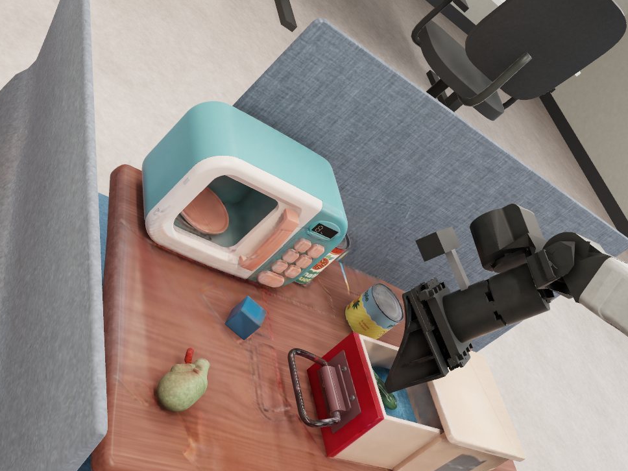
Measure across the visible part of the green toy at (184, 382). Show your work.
Physical size: about 4.0 cm
Opposite edges: (170, 370), (200, 397)
Apparent size = sqrt((200 - 170)^2 + (397 - 370)^2) = 40 px
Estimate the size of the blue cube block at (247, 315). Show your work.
Physical size: about 4.2 cm
Opposite edges: (234, 332), (258, 304)
Apparent size = sqrt((258 - 234)^2 + (332 - 304)^2) = 37 px
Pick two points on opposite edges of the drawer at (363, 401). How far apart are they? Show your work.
Physical size: about 16.4 cm
Opposite edges: (342, 340), (387, 468)
Apparent size = sqrt((387 - 342)^2 + (468 - 340)^2) = 136 px
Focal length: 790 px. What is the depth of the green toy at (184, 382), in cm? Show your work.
Distance = focal length * physical size / apparent size = 790 * 4.0 / 40 = 79.0 cm
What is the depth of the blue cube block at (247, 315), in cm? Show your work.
Distance = focal length * physical size / apparent size = 790 * 4.2 / 37 = 89.7 cm
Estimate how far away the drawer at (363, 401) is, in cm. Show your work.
Distance = focal length * physical size / apparent size = 790 * 16.4 / 136 = 95.3 cm
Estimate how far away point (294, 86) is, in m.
0.943
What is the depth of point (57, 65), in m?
0.876
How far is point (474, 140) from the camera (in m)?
1.073
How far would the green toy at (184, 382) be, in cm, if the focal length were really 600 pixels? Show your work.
Distance = focal length * physical size / apparent size = 600 * 4.0 / 40 = 60.0 cm
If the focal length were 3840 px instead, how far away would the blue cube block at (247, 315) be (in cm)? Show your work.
Distance = focal length * physical size / apparent size = 3840 * 4.2 / 37 = 435.9 cm
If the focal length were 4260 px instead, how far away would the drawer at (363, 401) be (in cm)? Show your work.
Distance = focal length * physical size / apparent size = 4260 * 16.4 / 136 = 513.7 cm
